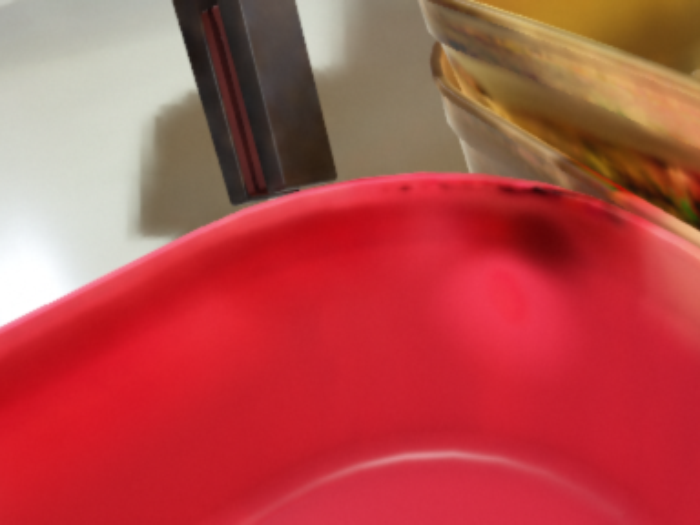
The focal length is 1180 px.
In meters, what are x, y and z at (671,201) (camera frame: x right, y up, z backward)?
(0.062, 0.012, -0.225)

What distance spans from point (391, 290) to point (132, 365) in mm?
55

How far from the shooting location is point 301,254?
243 mm

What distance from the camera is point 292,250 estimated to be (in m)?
0.24

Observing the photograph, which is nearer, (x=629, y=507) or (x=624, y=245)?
(x=624, y=245)

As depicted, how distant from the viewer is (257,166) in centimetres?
24.3

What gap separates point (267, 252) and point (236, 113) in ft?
0.10

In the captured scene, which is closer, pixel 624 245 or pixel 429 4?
pixel 624 245

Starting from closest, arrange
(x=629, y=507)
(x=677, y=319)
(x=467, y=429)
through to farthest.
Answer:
(x=677, y=319)
(x=629, y=507)
(x=467, y=429)

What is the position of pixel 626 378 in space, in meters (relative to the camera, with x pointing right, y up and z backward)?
(0.053, -0.022, -0.223)

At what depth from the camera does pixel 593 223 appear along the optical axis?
0.22 metres

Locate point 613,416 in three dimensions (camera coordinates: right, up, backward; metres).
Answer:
(0.052, -0.030, -0.230)

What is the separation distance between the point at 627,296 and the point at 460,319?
1.61 inches

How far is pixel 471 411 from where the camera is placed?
25.4 centimetres

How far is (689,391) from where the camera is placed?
20.8cm

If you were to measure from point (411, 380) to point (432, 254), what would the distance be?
30mm

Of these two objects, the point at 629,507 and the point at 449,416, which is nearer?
the point at 629,507

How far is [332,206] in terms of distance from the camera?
0.24m

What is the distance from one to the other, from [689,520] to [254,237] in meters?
0.10

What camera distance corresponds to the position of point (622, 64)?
0.679 ft

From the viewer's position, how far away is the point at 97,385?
0.23 m

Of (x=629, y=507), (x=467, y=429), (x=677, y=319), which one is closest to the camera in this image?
(x=677, y=319)

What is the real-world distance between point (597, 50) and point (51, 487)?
0.13 meters
